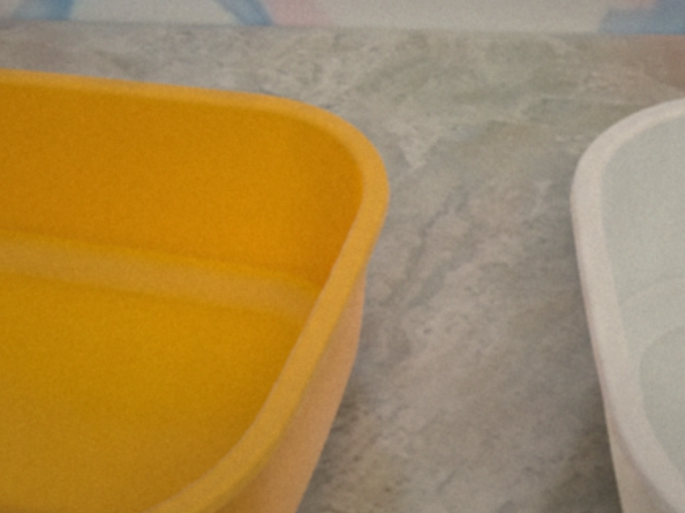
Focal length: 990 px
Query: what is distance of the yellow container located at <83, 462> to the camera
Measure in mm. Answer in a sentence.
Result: As far as I can tell, the yellow container located at <83, 462> is 270 mm from the camera.
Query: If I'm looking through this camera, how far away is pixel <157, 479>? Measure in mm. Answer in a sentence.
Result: Measured from the camera, pixel <157, 479> is 264 mm away.
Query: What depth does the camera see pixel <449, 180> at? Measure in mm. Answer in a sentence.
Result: In camera coordinates, pixel <449, 180> has a depth of 369 mm.
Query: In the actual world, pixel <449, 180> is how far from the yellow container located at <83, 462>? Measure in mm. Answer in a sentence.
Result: The direct distance between pixel <449, 180> and the yellow container located at <83, 462> works out to 170 mm.
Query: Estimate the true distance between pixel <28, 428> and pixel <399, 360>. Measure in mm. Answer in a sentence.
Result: The distance from pixel <28, 428> to pixel <399, 360> is 108 mm.
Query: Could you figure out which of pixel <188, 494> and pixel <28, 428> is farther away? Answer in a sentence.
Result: In terms of distance to the camera, between pixel <188, 494> and pixel <28, 428> the larger belongs to pixel <28, 428>.
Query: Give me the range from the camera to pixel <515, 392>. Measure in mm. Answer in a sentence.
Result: The depth at pixel <515, 392> is 284 mm.
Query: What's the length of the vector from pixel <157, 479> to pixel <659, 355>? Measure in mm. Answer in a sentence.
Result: The vector from pixel <157, 479> to pixel <659, 355> has a length of 146 mm.
